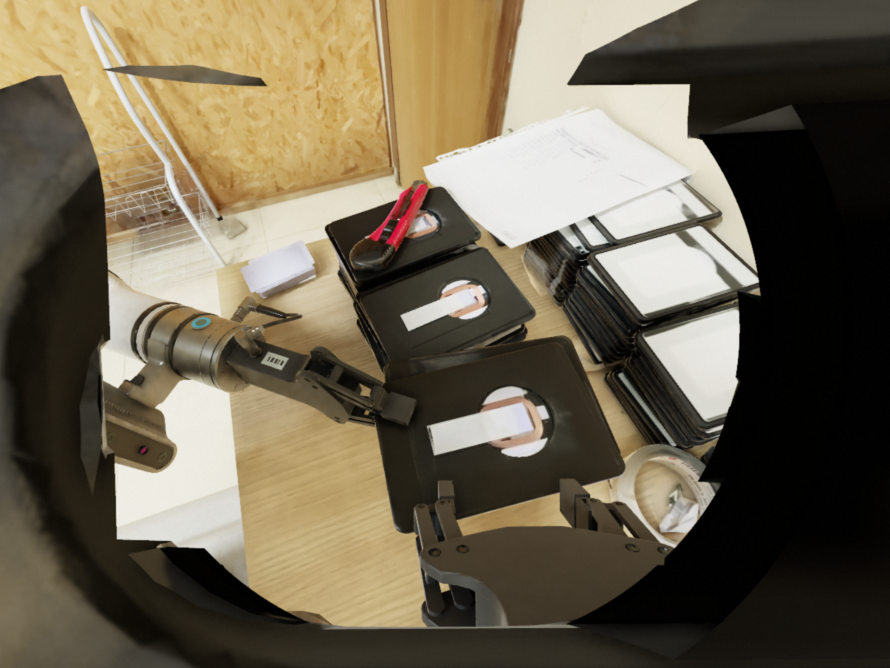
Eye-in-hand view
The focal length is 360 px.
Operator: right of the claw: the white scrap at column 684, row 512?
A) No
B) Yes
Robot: B
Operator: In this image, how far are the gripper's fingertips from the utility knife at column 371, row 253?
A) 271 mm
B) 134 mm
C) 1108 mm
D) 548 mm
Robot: A
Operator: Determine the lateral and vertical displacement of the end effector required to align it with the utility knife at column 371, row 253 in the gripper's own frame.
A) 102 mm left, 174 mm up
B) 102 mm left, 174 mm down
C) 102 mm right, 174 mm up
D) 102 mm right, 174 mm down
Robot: A
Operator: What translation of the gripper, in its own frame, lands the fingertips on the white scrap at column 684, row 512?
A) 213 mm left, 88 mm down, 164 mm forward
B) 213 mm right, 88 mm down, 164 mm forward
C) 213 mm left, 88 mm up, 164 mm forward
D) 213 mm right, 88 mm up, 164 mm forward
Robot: B
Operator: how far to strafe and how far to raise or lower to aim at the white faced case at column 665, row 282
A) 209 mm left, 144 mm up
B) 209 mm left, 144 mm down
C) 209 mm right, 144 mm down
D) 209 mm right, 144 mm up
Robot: D
